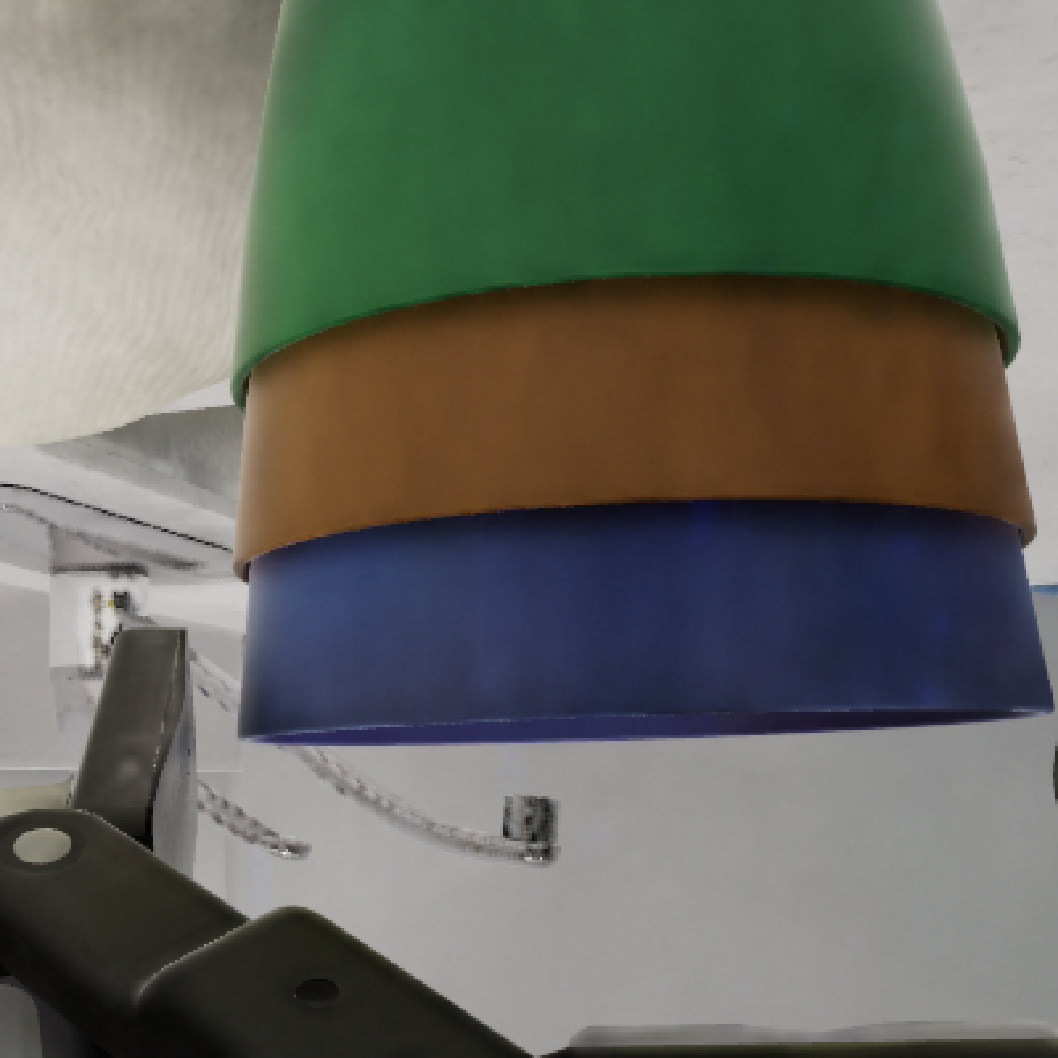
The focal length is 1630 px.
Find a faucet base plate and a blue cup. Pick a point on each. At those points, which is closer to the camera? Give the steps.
Faucet base plate: at (19, 532), depth ≈ 64.9 cm
Blue cup: at (651, 585), depth ≈ 12.5 cm
Depths: 12.5 < 64.9
Closer to the camera: blue cup
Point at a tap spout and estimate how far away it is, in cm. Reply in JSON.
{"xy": [522, 834], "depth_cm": 63.1}
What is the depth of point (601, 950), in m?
1.284
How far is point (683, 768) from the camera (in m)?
1.340
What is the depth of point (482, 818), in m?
1.262
